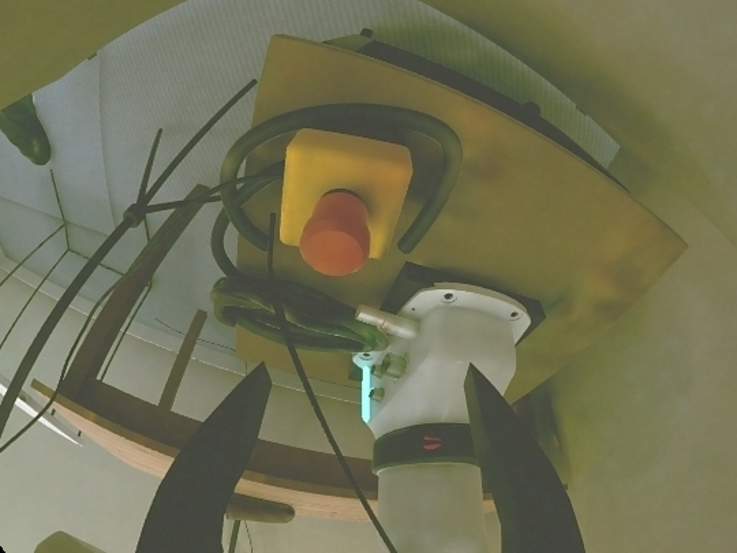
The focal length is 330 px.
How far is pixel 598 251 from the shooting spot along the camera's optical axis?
0.925ft

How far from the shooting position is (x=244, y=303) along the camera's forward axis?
30.8 centimetres

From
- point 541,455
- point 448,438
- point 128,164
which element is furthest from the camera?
point 128,164

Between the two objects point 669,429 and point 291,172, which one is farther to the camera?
point 669,429

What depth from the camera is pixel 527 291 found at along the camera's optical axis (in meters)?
0.328

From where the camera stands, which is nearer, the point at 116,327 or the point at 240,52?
the point at 116,327

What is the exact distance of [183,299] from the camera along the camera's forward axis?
128.8 centimetres

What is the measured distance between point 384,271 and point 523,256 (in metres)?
0.139

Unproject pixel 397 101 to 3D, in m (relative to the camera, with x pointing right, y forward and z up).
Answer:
(0.019, 0.205, 0.122)

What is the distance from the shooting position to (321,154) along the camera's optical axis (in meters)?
0.171

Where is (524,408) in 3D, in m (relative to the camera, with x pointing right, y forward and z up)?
(0.416, 0.756, -0.359)

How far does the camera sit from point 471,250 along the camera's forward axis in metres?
0.294

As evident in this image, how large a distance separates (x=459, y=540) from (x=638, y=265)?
35.0cm

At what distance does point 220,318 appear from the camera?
0.998ft

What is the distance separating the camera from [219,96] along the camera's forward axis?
0.705 m

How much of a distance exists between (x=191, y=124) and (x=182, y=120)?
35 millimetres

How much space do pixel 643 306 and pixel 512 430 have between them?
74.2 centimetres
